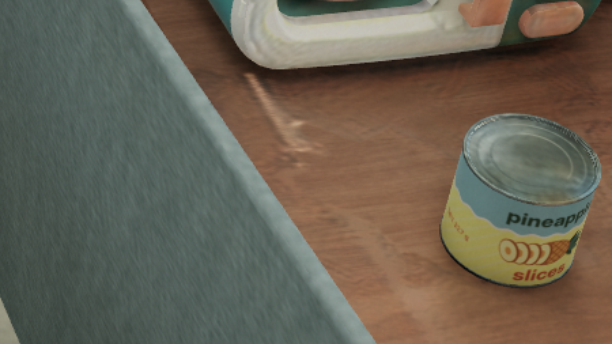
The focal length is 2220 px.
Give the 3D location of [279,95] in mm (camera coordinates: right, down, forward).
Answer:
(-13, -38, 1108)

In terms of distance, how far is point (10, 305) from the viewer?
130.3 centimetres

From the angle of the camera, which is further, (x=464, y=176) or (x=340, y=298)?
(x=464, y=176)

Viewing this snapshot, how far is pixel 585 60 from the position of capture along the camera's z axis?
1.179 metres

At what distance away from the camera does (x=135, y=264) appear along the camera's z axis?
1.006m

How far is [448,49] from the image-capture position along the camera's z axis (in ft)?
3.765

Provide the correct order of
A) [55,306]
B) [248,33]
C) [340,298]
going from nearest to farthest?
[340,298], [248,33], [55,306]

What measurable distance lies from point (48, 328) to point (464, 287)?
287 millimetres

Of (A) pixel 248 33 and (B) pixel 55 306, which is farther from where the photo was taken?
(B) pixel 55 306

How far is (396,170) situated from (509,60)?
0.123 meters

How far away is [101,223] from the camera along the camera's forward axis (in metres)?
1.044

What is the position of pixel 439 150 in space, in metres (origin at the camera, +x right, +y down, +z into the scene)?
(0.066, -0.011, 1.097)

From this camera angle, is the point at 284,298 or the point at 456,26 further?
the point at 456,26

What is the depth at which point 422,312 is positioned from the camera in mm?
1004

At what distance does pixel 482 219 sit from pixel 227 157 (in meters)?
0.203

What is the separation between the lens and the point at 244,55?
1.129m

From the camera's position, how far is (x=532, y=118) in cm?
104.3

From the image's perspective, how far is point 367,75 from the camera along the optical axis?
3.723 ft

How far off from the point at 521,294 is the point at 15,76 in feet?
0.943

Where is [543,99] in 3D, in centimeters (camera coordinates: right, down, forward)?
(12.2, -3.7, 114.5)

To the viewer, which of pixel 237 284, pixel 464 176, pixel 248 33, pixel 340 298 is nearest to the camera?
pixel 340 298

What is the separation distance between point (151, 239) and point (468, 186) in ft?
0.489

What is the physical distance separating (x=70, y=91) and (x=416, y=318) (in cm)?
19.2
